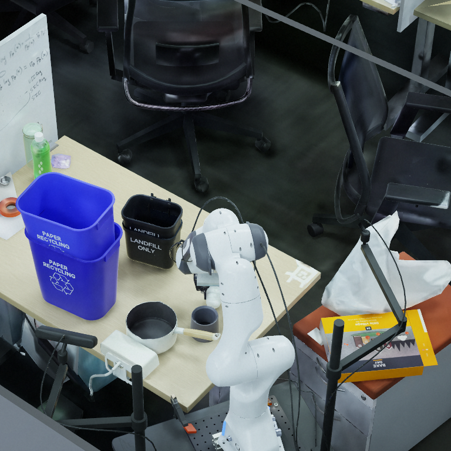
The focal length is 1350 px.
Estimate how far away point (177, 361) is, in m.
4.279
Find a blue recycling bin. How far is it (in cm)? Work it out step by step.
Position in the image: (94, 242)
Opposite edges: (20, 194), (114, 232)
Apparent span = sqrt((114 - 20)**2 + (232 - 194)**2) = 101 px
Physical span ~ 31.5 cm
Depth = focal length * physical span / apparent span = 1350 * 31.5 / 101 = 421.0 cm
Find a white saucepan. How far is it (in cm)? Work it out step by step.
Position in the image: (151, 315)
Opposite edges: (158, 353), (177, 318)
Apparent span = sqrt((177 - 158)**2 + (353 - 318)**2) = 40 px
Physical span ~ 12.7 cm
Depth = focal length * physical span / apparent span = 1350 * 12.7 / 40 = 428.6 cm
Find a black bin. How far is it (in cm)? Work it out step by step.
Position in the image: (141, 221)
Opposite edges: (124, 206), (180, 222)
Apparent span = sqrt((180 - 124)**2 + (222 - 206)**2) = 58 px
Physical span ~ 19.9 cm
Depth = focal length * physical span / apparent span = 1350 * 19.9 / 58 = 463.2 cm
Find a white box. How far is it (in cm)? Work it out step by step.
Position in the image: (109, 347)
Opposite edges: (100, 343), (150, 373)
Apparent span = sqrt((150 - 100)**2 + (373 - 343)**2) = 58 px
Physical span ~ 18.6 cm
Depth = focal length * physical span / apparent span = 1350 * 18.6 / 58 = 432.9 cm
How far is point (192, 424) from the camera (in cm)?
411.5
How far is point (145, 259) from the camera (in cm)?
454.7
